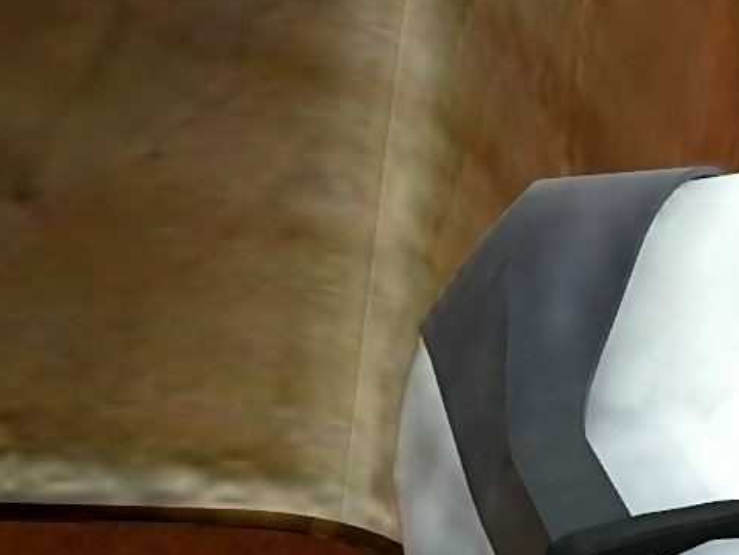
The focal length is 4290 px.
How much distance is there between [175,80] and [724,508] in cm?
62.5

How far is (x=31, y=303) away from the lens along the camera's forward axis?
3.647 ft

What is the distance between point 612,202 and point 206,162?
0.509 metres

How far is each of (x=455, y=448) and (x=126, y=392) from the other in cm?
51.1

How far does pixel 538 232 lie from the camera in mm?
600

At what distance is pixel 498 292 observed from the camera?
0.593 meters

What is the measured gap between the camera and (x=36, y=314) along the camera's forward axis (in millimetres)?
1110

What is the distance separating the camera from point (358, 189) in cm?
110.0

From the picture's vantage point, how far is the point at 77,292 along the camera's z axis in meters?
1.108

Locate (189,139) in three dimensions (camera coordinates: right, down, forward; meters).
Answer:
(-0.047, -0.036, 1.111)

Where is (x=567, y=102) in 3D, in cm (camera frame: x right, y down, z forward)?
(5.7, -5.0, 123.1)

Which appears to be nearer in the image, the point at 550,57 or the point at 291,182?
the point at 291,182

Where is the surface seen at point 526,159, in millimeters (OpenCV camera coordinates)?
(44, -33, 1195)

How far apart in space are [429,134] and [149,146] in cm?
7.3

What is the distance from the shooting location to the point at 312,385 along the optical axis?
1.082 metres

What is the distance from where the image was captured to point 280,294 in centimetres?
108.9

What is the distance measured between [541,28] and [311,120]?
0.123 meters

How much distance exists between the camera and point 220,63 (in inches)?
43.91

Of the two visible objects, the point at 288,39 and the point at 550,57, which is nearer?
the point at 288,39

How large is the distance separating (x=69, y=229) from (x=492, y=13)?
13.5 centimetres
